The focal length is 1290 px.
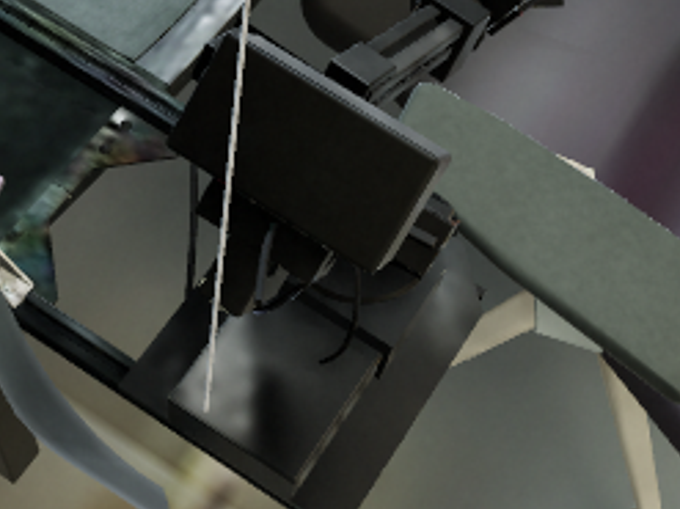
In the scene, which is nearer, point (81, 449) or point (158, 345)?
point (81, 449)

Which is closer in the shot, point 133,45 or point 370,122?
point 370,122

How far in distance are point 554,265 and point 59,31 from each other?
1.310ft

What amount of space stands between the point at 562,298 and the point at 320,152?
0.492 metres

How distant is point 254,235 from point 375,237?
0.052 m

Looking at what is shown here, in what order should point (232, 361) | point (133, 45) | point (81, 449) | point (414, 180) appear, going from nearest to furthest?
point (414, 180)
point (81, 449)
point (232, 361)
point (133, 45)

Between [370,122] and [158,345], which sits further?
[158,345]

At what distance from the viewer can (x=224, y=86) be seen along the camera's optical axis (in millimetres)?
498

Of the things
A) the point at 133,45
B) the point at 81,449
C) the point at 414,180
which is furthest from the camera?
the point at 133,45

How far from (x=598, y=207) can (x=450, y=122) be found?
13.2cm

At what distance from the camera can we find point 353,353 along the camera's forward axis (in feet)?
2.598

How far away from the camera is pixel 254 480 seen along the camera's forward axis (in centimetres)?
79.8

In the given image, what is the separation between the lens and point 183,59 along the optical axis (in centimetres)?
94.6

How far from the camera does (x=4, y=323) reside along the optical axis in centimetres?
63.9

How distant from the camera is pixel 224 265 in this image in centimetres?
51.8

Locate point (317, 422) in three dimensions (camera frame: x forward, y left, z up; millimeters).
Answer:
(771, 13, -100)

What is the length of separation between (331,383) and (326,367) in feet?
0.036

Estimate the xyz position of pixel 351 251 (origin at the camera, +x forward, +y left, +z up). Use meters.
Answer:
(0.495, -0.004, 0.001)

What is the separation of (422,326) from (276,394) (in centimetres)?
12.3

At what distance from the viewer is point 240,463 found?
785 mm

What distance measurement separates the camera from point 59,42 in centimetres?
92.3

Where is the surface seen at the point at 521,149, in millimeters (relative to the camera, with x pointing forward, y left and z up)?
(997, -141, 81)

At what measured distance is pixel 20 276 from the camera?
2.724 ft
